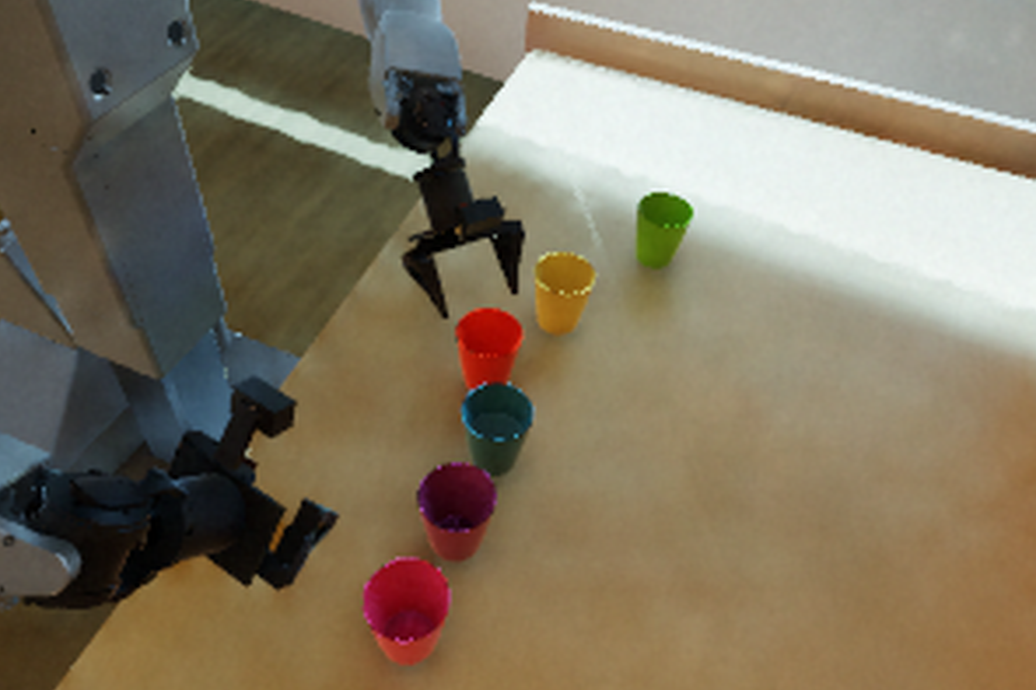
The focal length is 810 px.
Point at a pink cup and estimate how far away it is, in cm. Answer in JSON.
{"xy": [407, 583], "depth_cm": 76.1}
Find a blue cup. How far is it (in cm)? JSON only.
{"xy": [484, 411], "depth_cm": 90.4}
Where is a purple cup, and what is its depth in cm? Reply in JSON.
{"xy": [463, 513], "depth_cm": 85.8}
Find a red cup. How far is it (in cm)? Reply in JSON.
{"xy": [495, 330], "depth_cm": 97.6}
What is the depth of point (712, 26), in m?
2.39
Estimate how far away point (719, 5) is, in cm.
233.8
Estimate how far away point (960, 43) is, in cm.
212.6
